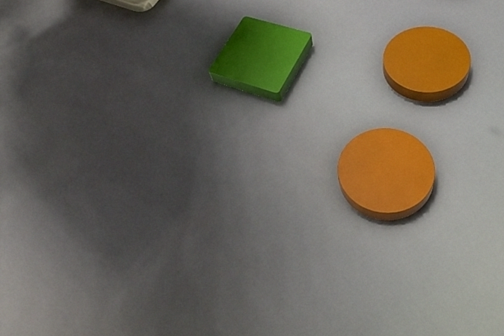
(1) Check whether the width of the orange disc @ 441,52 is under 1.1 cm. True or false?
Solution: False
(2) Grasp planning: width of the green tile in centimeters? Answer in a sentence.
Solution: It measures about 2.6 cm.
